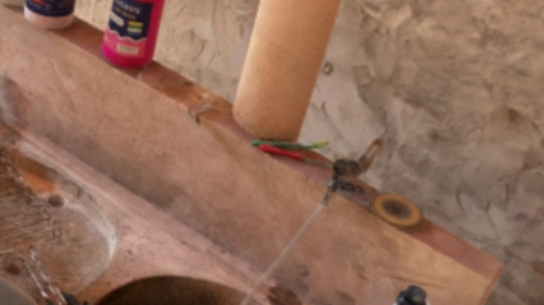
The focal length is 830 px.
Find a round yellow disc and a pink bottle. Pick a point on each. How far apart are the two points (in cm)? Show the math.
Round yellow disc: at (409, 208), depth ≈ 146.0 cm
Pink bottle: at (125, 43), depth ≈ 163.5 cm
Offset in the image plane ≈ 60.0 cm
Depth offset = 163.5 − 146.0 = 17.5 cm
Total distance = √(offset in the image plane² + depth offset²) = √(60.0² + 17.5²) = 62.5 cm
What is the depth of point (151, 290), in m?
1.610
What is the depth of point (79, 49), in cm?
170.8
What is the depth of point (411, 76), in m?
1.868
